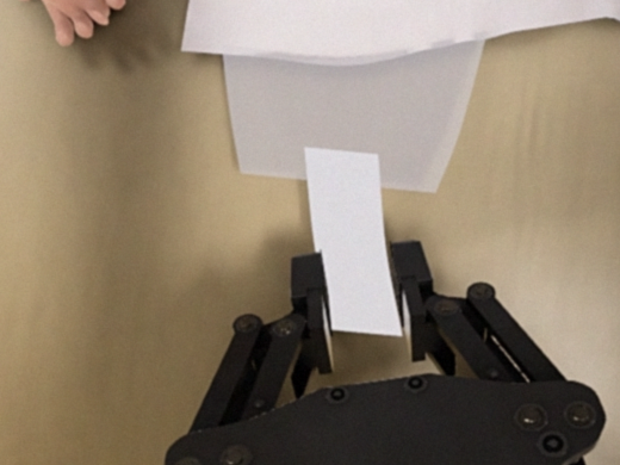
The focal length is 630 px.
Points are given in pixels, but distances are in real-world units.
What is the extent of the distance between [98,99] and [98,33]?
0.075 feet

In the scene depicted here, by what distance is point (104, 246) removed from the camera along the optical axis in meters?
0.196

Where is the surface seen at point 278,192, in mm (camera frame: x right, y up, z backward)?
(-10, 12, -194)

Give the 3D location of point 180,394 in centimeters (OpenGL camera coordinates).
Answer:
(-4.2, -5.2, -19.6)

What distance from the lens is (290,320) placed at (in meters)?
0.154

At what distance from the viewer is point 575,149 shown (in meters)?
0.190

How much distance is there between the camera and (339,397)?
129 mm

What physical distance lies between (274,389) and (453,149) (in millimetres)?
97

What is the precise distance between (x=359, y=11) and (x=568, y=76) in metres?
0.072

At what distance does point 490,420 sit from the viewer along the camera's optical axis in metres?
0.119

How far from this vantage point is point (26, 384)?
0.198 meters

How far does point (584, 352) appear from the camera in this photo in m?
0.190

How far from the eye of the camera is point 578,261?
0.624ft

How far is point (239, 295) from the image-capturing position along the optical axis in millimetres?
195

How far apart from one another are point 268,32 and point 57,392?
0.453 ft

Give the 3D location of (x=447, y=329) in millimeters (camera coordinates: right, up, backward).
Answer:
(32, -23, -145)
